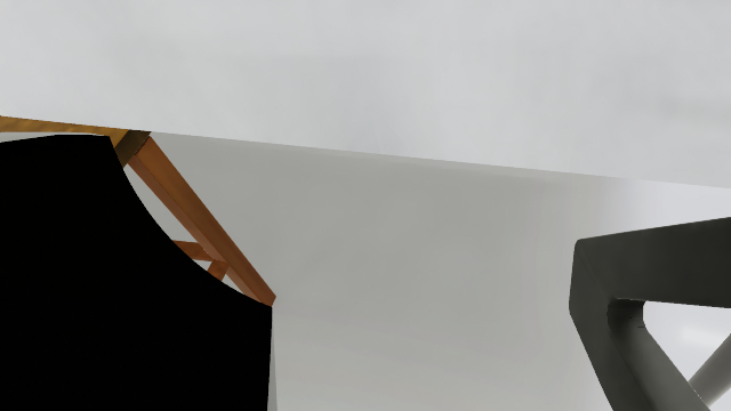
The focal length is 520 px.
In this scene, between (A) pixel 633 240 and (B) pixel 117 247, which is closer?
(B) pixel 117 247

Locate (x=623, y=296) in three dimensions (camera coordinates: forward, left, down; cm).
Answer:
(7.7, -3.8, 1.4)

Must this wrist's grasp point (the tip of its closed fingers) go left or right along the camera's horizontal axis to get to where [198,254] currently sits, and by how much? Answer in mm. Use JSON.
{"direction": "left", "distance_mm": 255}

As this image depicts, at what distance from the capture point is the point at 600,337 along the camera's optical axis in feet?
0.276

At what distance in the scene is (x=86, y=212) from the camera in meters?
0.017

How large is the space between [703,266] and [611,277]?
21mm

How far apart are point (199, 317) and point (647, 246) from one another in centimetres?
6.9

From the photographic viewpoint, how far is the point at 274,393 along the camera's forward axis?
0.058 feet

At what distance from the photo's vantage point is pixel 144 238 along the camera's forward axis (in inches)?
0.66

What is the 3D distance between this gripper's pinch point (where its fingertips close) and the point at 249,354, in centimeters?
7.9

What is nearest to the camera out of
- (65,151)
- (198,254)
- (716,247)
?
(65,151)

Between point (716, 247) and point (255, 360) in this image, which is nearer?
point (255, 360)

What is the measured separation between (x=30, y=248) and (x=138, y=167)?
655 millimetres

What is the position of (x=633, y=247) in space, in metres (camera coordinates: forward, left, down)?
(0.074, -0.038, 0.006)

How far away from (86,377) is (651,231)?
7.1 centimetres

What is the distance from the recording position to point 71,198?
0.016 meters

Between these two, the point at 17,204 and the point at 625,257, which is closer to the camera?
the point at 17,204

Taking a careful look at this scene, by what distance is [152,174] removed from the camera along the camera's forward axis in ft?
2.037

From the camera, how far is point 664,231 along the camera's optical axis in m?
0.067

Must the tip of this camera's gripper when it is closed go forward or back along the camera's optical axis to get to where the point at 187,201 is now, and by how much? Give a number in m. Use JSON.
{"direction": "forward", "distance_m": 0.587}

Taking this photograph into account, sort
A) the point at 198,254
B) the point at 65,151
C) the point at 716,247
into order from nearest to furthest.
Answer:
the point at 65,151
the point at 716,247
the point at 198,254

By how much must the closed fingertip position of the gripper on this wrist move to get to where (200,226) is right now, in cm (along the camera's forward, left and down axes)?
(61.9, 22.1, 1.6)

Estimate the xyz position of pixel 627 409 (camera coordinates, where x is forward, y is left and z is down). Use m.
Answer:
(0.076, -0.039, 0.030)

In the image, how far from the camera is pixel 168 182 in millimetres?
645

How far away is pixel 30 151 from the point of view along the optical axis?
0.016 m
